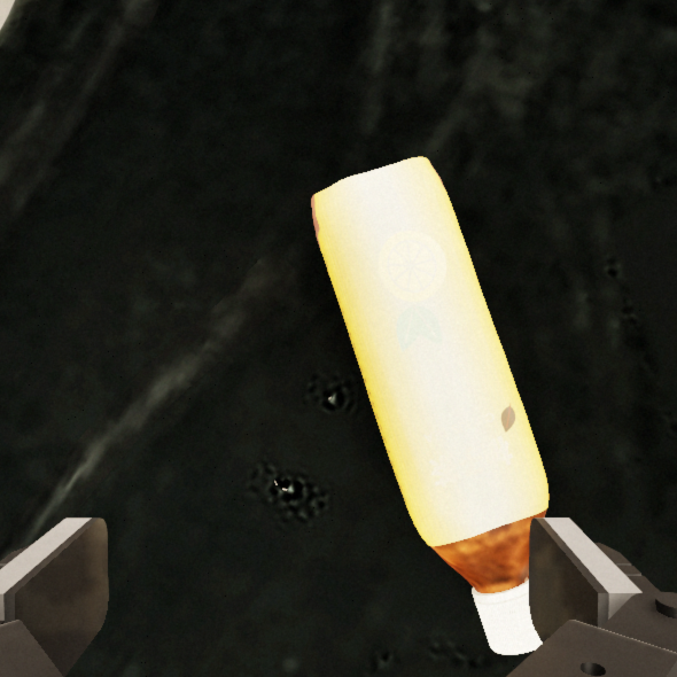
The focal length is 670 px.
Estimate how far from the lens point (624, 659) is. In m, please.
approximately 0.069 meters
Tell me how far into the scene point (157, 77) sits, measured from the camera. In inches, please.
approximately 13.9 inches
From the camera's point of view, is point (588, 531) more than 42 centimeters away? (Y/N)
N
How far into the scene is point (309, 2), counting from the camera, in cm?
approximately 35.3 centimeters
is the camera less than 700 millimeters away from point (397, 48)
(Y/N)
Y
